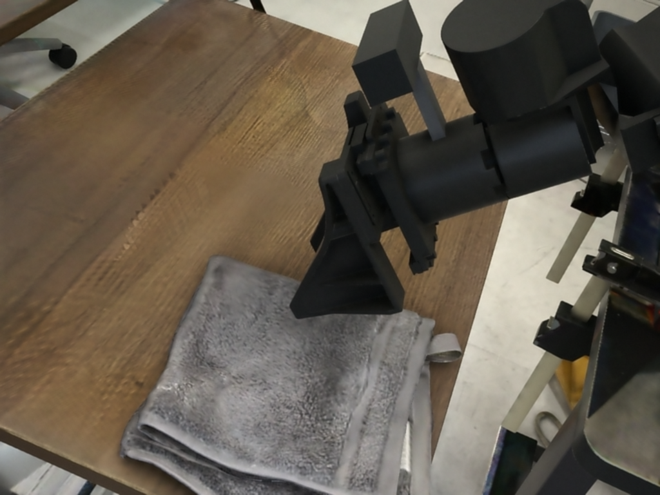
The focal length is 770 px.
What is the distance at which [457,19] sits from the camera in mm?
411

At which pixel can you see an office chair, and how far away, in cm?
(67, 53), 200.5 cm

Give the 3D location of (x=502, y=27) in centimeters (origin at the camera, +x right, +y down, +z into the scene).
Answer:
(8.7, -11.1, 38.8)

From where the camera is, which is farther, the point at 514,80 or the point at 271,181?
the point at 271,181

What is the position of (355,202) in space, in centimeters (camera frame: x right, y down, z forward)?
(1.4, -2.5, 43.0)

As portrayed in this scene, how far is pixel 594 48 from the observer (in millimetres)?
400

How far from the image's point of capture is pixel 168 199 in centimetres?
65.2

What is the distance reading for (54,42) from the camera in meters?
1.963

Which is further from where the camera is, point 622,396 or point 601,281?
point 601,281

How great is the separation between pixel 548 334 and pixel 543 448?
809mm

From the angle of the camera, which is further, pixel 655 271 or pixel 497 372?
pixel 497 372

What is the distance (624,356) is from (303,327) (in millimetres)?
262

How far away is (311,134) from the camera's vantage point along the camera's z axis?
0.767 metres

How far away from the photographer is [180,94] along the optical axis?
2.541 ft

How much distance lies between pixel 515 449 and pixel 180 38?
0.921m

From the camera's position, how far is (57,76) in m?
2.004

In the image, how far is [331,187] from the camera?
434 millimetres

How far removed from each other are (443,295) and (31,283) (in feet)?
1.039
